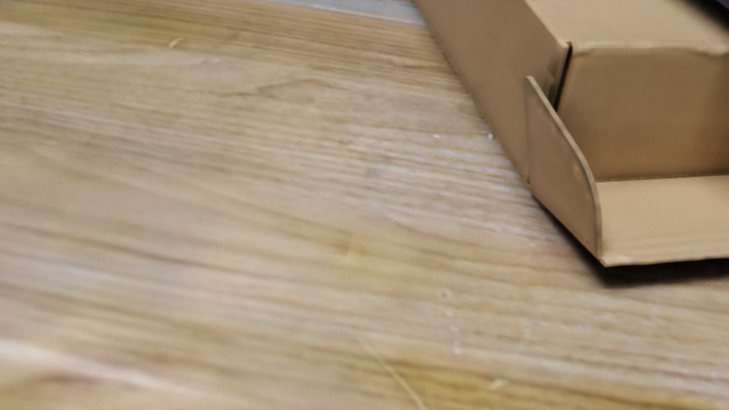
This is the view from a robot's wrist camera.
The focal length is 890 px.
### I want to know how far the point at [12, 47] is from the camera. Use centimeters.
36.9

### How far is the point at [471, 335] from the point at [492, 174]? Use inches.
3.4

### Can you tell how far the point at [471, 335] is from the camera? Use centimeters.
27.4

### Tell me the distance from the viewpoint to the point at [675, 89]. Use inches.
12.6

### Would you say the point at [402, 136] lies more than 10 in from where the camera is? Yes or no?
yes

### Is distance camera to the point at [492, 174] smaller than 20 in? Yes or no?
yes

